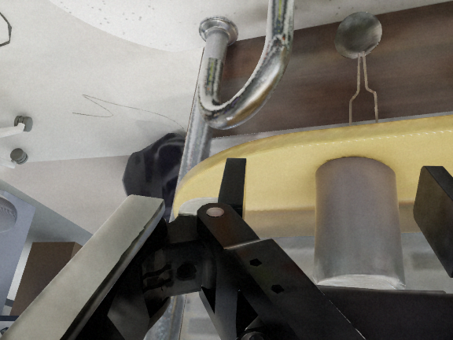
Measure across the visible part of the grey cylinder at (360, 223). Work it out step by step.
Physical size ≈ 4.1 cm
Endpoints: (315, 223), (400, 223)
Size in pixels = 400 − 315 = 85 px
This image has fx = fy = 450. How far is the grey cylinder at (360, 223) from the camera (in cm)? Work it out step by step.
Depth = focal length × physical size ÷ size in pixels = 450 × 4.1 ÷ 85 = 21.7 cm
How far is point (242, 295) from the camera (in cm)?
9.6
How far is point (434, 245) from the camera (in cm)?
14.5
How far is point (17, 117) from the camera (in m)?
1.76
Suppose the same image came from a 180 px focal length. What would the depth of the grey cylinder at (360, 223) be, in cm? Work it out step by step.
Depth = focal length × physical size ÷ size in pixels = 180 × 4.1 ÷ 85 = 8.7 cm
